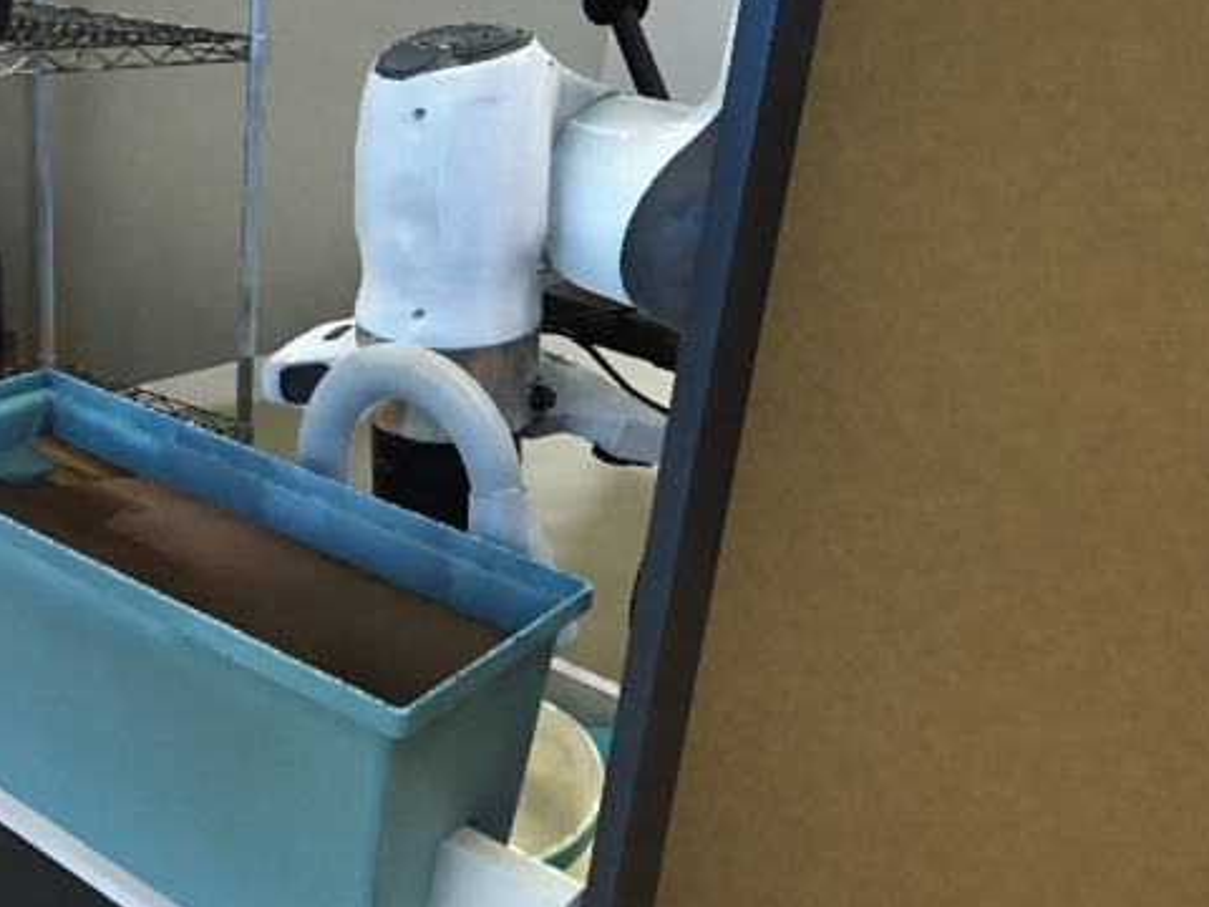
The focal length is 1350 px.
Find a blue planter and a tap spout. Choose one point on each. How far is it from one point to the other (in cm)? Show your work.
Blue planter: pixel (217, 648), depth: about 38.0 cm
Tap spout: pixel (520, 530), depth: about 45.0 cm
Gap in the image plane: about 9.1 cm
Depth gap = 45.0 - 38.0 = 7.0 cm
Distance = sqrt(gap in the image plane^2 + depth gap^2) = sqrt(9.1^2 + 7.0^2) = 11.5 cm
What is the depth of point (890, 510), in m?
0.340
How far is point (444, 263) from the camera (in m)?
0.581
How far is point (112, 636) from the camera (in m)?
0.414
